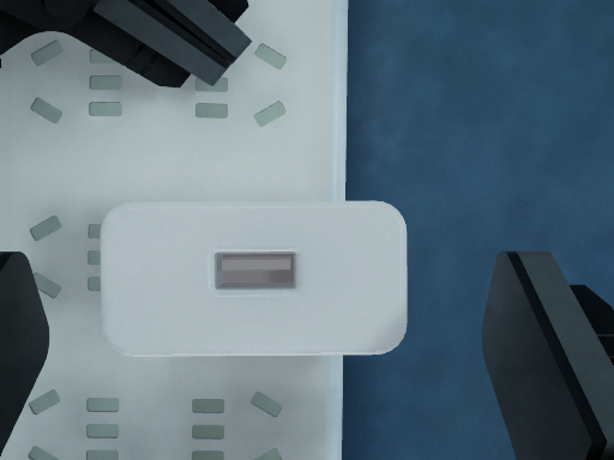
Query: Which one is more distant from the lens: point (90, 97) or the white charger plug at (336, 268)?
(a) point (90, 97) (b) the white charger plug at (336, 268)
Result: (a) point (90, 97)
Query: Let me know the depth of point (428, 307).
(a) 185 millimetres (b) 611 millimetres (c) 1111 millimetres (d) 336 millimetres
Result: (a) 185 millimetres
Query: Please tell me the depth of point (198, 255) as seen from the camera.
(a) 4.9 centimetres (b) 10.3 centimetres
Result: (b) 10.3 centimetres
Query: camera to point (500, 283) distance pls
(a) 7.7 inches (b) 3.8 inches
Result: (b) 3.8 inches
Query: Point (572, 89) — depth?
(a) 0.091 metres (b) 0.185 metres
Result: (b) 0.185 metres
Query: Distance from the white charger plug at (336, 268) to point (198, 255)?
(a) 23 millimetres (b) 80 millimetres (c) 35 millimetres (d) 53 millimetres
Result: (a) 23 millimetres
